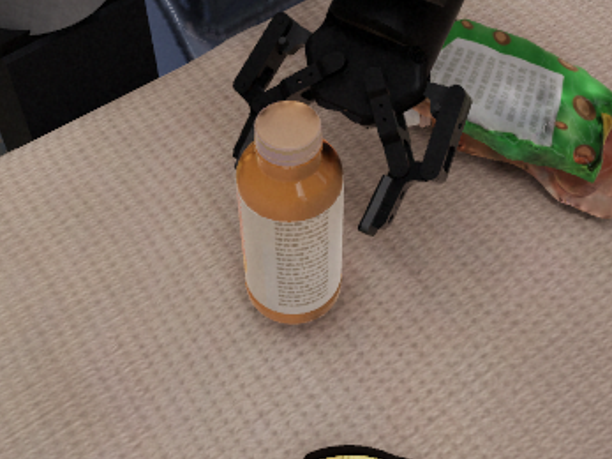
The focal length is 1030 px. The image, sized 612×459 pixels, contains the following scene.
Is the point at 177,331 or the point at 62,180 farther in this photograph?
the point at 62,180

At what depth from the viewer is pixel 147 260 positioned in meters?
0.75

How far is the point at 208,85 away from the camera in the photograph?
0.85 m

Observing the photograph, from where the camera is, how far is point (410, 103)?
62.8 centimetres

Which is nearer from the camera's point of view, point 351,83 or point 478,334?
point 351,83

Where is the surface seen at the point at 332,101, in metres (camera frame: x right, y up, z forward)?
(0.016, 0.080, 0.639)

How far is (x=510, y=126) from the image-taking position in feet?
2.47

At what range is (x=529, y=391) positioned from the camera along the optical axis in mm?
688

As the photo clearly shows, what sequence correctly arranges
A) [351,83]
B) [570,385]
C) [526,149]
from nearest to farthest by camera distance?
[351,83] < [570,385] < [526,149]

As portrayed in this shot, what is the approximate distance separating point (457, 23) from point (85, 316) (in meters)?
0.38

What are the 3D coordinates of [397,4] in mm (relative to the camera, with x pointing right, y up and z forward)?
(54, 133, 604)

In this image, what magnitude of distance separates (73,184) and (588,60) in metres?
0.43

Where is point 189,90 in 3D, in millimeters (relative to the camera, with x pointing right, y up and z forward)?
(-97, 115, 845)

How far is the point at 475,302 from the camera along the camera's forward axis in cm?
72.6

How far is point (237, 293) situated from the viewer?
0.73 metres

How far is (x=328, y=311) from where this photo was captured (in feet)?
2.38

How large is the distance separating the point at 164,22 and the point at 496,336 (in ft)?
1.79

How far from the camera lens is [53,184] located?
0.79 meters

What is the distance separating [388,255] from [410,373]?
0.310ft

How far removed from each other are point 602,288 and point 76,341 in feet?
1.21

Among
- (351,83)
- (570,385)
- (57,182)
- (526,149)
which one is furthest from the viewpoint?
(57,182)

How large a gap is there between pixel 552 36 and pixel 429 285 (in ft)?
0.90
